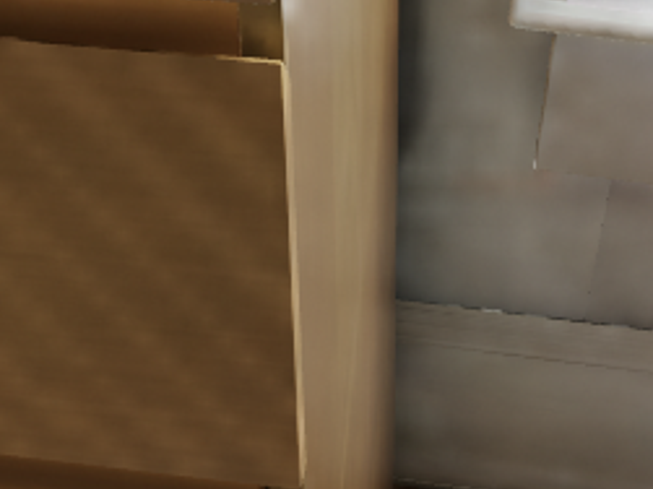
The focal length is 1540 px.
Prompt: Could you tell me how far apart the surface at (347, 152) and the surface at (474, 204) really are?
Response: approximately 40 centimetres

Prompt: Give me the depth of the surface at (110, 123).
Response: approximately 53 centimetres

Prompt: What is the Euclidean distance between the surface at (412, 105) and the surface at (11, 420)?
Response: approximately 53 centimetres

Prompt: How far from the camera would you say the surface at (412, 105) is?
Response: approximately 110 centimetres

Prompt: Where along the depth axis is the surface at (55, 279), counting from the camera?
Response: approximately 58 centimetres

Prompt: From the camera's viewpoint, is the surface at (474, 204) closer in than the surface at (11, 420)?
Response: no

Prompt: Which is closer to where the photo was taken from, the surface at (209, 274) or the surface at (347, 152)?
Response: the surface at (209, 274)

